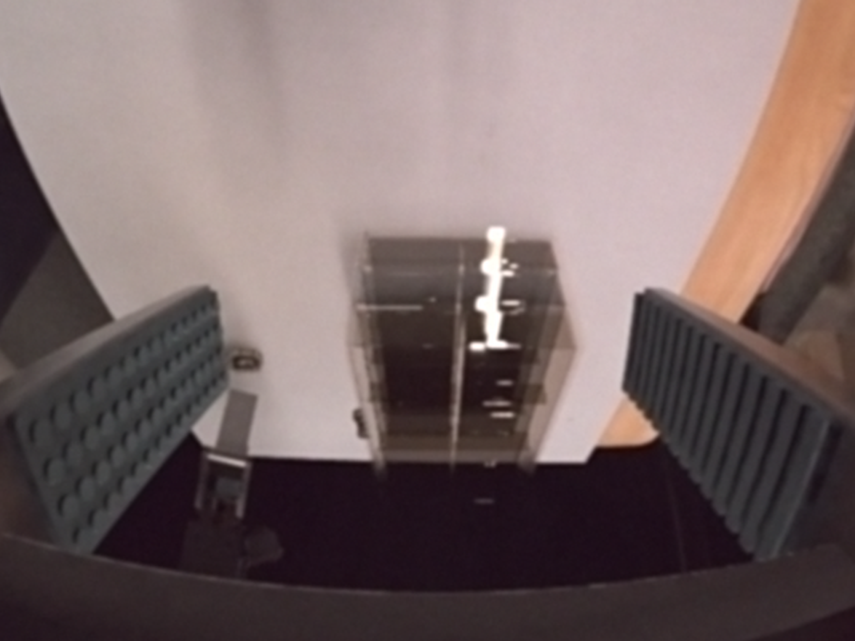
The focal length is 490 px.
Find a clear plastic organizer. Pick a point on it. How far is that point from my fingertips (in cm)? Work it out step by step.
Where the fingertips would meet: pixel (426, 319), depth ≈ 11.1 cm
Clear plastic organizer: pixel (440, 347), depth ≈ 25.8 cm
Forward = object depth - fingertip depth = 25.8 - 11.1 = 14.7 cm
Right of the fingertips ≈ 0.2 cm
Down from the fingertips ≈ 0.0 cm
Distance = sqrt(forward^2 + right^2 + down^2) = sqrt(14.7^2 + 0.2^2 + 0.0^2) = 14.7 cm
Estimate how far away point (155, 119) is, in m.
0.237
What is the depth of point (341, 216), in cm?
30.8
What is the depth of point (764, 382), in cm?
5.3
